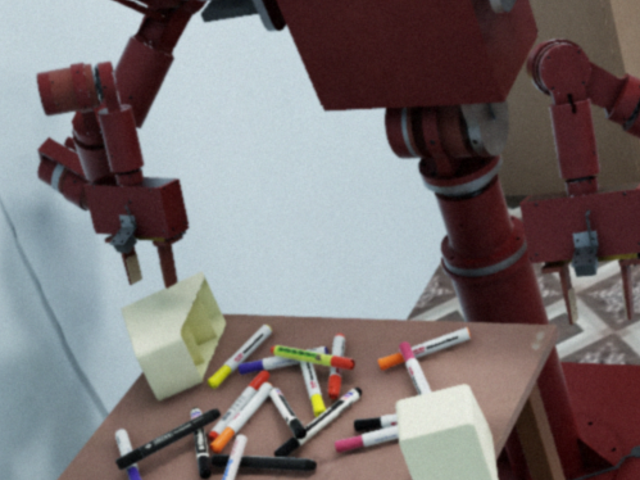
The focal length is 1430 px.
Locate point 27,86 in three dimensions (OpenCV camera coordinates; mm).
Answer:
(-456, -238, 2282)

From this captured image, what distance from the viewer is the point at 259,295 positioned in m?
2.836

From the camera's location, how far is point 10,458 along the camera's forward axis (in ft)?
7.311

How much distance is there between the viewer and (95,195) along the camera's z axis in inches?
80.38

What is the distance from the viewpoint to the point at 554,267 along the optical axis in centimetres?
164.9

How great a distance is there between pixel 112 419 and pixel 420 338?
1.489ft

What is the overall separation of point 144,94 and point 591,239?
840 mm

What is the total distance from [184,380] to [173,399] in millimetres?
31

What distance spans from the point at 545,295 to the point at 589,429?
32.16 inches

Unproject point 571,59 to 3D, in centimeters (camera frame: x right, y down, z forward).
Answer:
(28.2, -20.2, 160.0)

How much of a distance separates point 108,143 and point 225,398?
1.265ft

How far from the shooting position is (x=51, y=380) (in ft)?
7.606

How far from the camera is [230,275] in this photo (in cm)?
275.0

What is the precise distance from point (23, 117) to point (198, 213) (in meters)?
0.477

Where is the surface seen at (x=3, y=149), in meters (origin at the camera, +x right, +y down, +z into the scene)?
(-0.485, -0.137, 2.236)

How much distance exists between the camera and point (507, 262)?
7.091ft

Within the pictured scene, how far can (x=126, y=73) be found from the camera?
2.179 m

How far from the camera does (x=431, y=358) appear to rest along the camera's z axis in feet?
6.281
